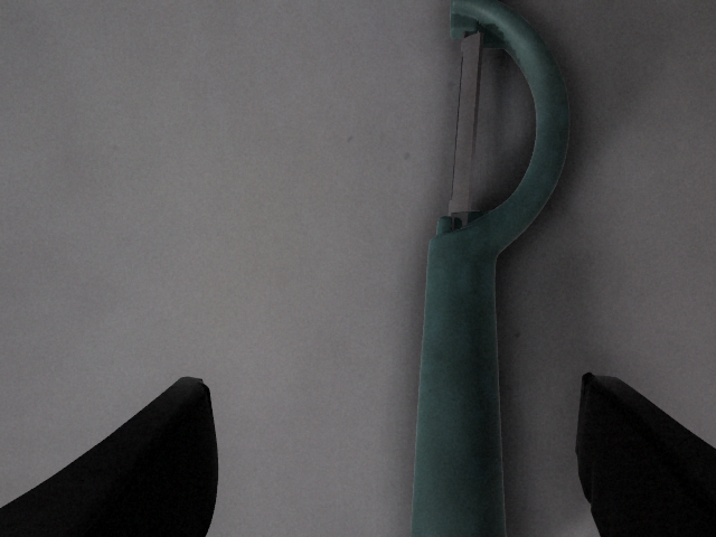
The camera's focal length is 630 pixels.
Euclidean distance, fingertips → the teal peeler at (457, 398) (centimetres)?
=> The gap is 3.2 cm.
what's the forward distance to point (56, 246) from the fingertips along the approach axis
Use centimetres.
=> 8.1 cm in the pointing direction.
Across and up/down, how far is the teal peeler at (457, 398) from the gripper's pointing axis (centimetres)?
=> Shift 1.3 cm right and 1.3 cm down.
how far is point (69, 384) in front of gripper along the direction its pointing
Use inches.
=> About 2.4 in along the axis.
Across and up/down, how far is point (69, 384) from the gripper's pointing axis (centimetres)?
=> Shift 9.5 cm left and 2.7 cm down.
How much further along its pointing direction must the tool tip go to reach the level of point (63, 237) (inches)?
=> 3.2 in.
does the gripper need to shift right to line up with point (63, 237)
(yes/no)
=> no
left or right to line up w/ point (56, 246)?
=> Confirmed: left.
